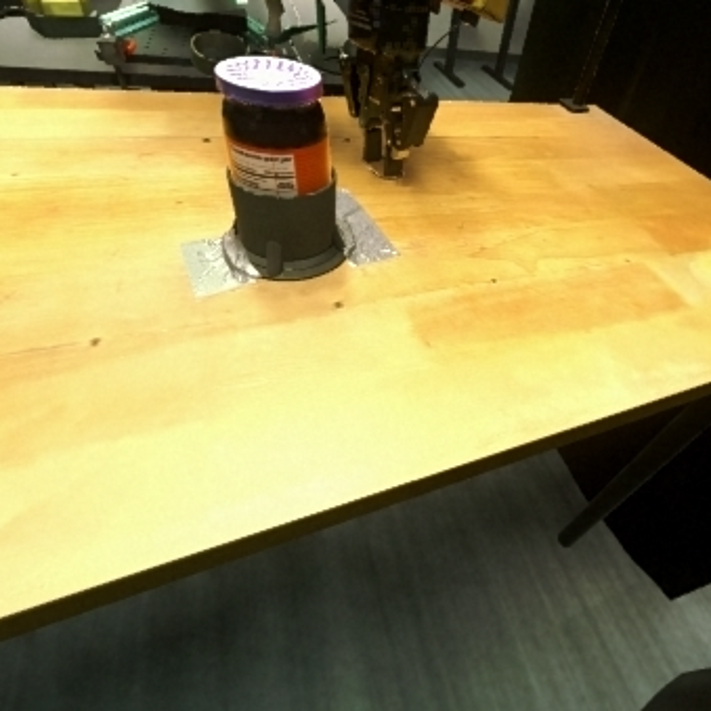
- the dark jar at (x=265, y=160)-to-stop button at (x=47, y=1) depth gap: 41.9 centimeters.
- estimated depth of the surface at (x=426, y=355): 29.6 centimeters.
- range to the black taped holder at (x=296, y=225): 32.5 centimeters.
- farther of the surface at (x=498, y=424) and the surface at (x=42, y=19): The surface at (x=42, y=19).
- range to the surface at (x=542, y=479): 110.4 centimeters.
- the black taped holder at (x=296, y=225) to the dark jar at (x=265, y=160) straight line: 5.2 centimeters.
